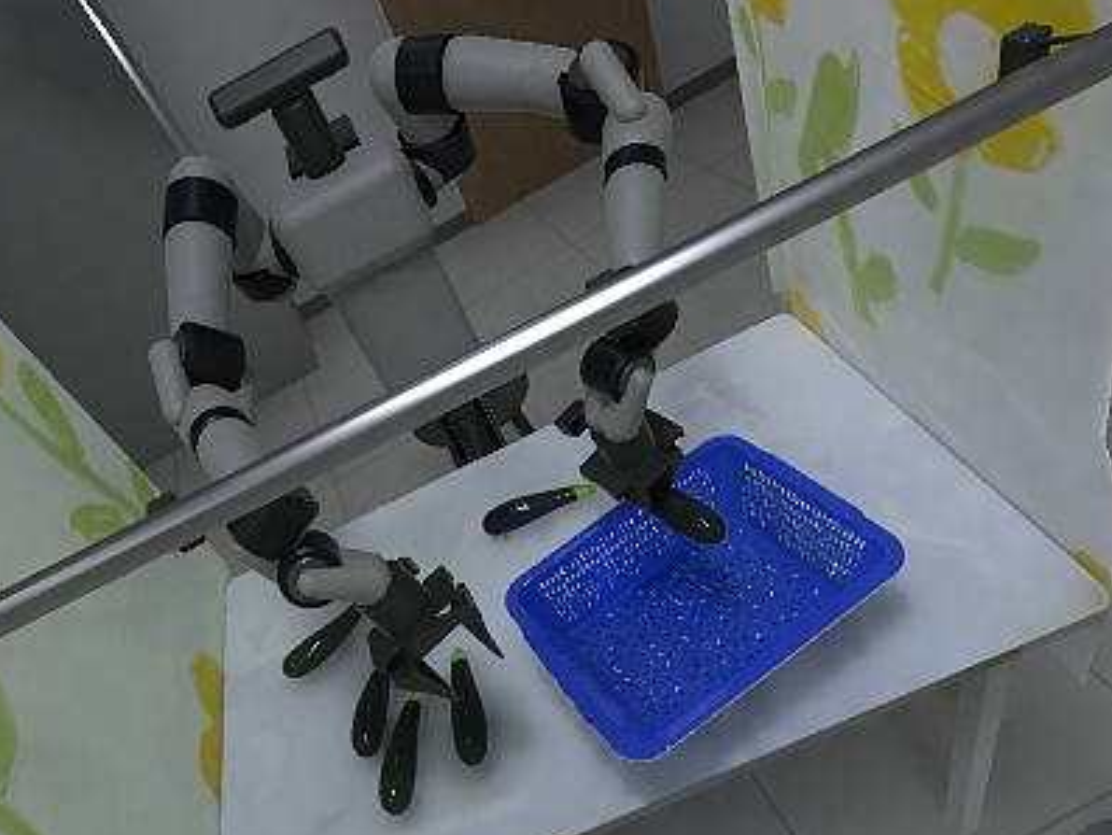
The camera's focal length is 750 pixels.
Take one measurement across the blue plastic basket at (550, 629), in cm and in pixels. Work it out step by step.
Actual span ≈ 36.9 cm
Edges: (560, 689), (824, 487)
Apparent span = √((824 − 560)² + (689 − 487)²) = 332 px
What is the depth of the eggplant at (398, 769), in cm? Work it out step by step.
Actual span ≈ 14.8 cm
Edges: (393, 815), (406, 697)
Apparent span = √((406 − 393)² + (815 − 697)²) = 119 px
Distance from the camera = focal length × actual span / apparent span = 750 × 14.8 / 119 = 93.3 cm
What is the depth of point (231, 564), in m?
2.532
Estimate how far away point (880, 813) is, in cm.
134.5
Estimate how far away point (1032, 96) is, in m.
0.276
